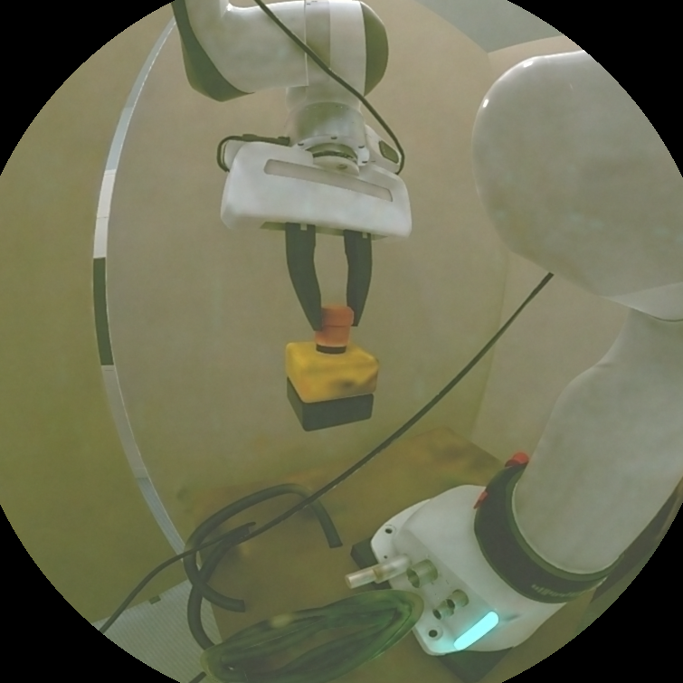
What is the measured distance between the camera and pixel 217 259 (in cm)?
33.0

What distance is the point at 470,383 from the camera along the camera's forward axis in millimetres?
653

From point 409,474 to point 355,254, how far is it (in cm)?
33.0

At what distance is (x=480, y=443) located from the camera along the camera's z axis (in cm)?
71.7

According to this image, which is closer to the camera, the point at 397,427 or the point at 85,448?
the point at 85,448

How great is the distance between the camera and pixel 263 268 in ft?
1.191

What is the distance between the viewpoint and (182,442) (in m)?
0.375

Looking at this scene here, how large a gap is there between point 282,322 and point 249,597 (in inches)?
14.60

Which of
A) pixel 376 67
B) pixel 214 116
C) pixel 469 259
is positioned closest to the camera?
pixel 376 67

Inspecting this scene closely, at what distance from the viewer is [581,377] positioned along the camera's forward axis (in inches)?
4.44

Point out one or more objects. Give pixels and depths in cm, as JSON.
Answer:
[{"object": "emergency stop button", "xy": [325, 383], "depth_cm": 21.8}]

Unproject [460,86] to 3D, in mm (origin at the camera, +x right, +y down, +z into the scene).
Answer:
(320, -680, 402)

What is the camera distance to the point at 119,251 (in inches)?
10.25

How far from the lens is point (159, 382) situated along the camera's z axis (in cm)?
33.6

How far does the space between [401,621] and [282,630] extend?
0.307 ft

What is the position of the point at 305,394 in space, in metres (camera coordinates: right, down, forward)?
(-0.030, 0.045, 0.214)

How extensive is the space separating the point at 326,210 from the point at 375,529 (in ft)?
1.163

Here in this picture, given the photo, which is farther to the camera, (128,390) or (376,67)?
(128,390)
